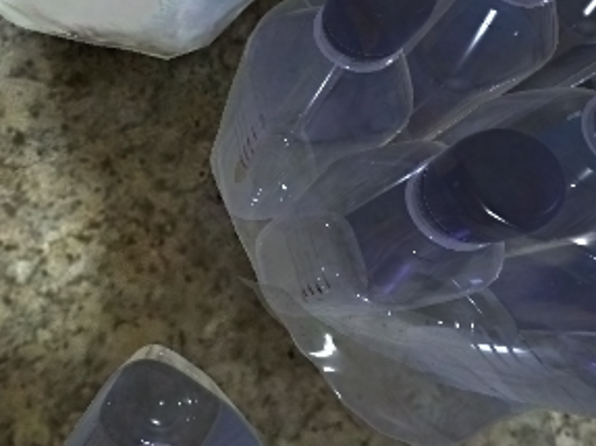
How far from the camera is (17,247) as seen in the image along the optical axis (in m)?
0.248

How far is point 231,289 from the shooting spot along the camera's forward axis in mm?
286

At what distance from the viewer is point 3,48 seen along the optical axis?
0.894ft

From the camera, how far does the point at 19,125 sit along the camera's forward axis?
0.265 m

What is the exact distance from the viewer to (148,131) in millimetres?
292

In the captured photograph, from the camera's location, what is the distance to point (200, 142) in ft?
0.992

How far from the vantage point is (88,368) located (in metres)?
0.248

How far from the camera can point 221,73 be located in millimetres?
319

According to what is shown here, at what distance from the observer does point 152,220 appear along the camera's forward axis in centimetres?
28.0
